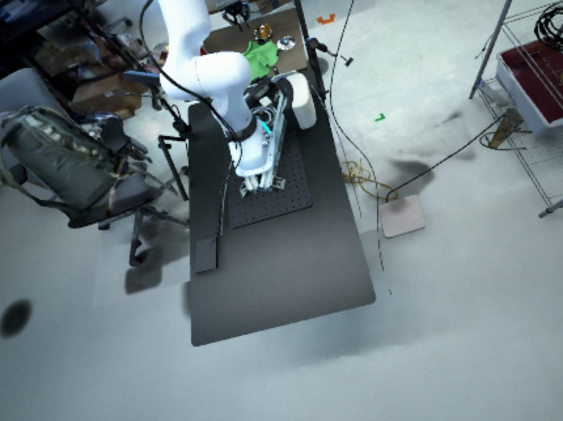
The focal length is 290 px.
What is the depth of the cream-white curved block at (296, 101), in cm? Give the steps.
Physical size ~ 21.8 cm
Opposite edges: (286, 73), (305, 127)
Size in the image = sqrt((305 - 286)**2 + (127 - 73)**2) = 57 px
Distance = focal length * physical size / size in the image = 290 * 21.8 / 57 = 110.9 cm
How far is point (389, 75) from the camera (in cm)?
215.2
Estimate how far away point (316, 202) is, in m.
1.046
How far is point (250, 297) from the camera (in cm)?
95.0
